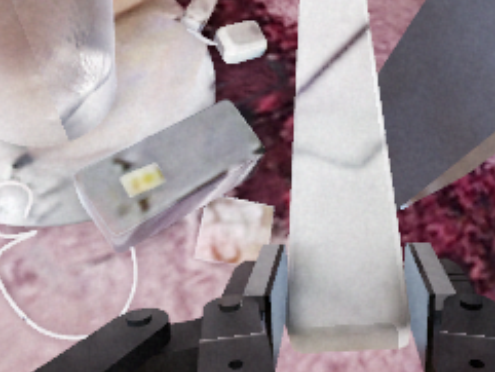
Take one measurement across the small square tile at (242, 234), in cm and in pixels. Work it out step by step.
Physical size: about 8.3 cm
Edges: (201, 226), (268, 239)
Size in the image = sqrt((268 - 201)^2 + (239 - 226)^2) = 68 px
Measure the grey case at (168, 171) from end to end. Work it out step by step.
Physical size: about 20.0 cm
Edges: (90, 217), (248, 125)
Size in the image = sqrt((248 - 90)^2 + (217 - 125)^2) = 183 px
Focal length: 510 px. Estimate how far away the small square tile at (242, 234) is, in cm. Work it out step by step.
Depth = focal length * physical size / size in the image = 510 * 8.3 / 68 = 62.2 cm
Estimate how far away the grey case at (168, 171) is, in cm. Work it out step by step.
Depth = focal length * physical size / size in the image = 510 * 20.0 / 183 = 55.7 cm
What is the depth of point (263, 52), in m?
0.730
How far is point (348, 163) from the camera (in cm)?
18.8
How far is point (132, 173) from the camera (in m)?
0.539
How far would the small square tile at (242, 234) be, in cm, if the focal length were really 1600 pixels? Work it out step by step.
Depth = focal length * physical size / size in the image = 1600 * 8.3 / 68 = 195.3 cm
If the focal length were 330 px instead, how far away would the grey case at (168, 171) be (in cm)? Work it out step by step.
Depth = focal length * physical size / size in the image = 330 * 20.0 / 183 = 36.1 cm
